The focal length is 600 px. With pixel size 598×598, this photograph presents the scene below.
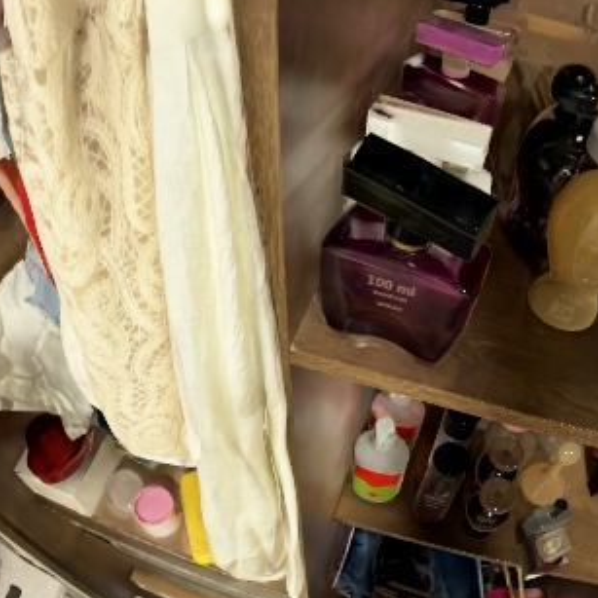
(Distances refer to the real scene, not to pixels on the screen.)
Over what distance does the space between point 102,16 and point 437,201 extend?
16.7 cm

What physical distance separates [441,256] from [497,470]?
613 millimetres

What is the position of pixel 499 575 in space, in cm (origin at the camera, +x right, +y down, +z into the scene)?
(47.6, 67.0, 128.3)

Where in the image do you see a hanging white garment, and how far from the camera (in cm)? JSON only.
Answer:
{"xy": [217, 149], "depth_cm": 21.4}

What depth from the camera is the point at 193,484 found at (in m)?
0.928

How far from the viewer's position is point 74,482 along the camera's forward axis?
2.879 ft

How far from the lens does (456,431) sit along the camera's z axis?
769mm

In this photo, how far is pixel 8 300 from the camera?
77.2 centimetres

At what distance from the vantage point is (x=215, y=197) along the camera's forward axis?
0.229 m

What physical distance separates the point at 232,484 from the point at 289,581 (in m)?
0.160

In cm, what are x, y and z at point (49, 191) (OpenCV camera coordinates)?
(-11.2, -4.8, 25.1)

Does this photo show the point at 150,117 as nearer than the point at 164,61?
No

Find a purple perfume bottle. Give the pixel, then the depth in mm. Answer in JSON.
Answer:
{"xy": [400, 291], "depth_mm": 293}

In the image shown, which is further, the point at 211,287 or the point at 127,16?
the point at 211,287

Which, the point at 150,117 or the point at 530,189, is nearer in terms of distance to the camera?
the point at 150,117

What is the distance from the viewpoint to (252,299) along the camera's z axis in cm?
27.4

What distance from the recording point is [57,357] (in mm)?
784

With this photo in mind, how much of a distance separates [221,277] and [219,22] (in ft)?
0.369

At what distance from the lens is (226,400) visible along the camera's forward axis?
32.5 cm
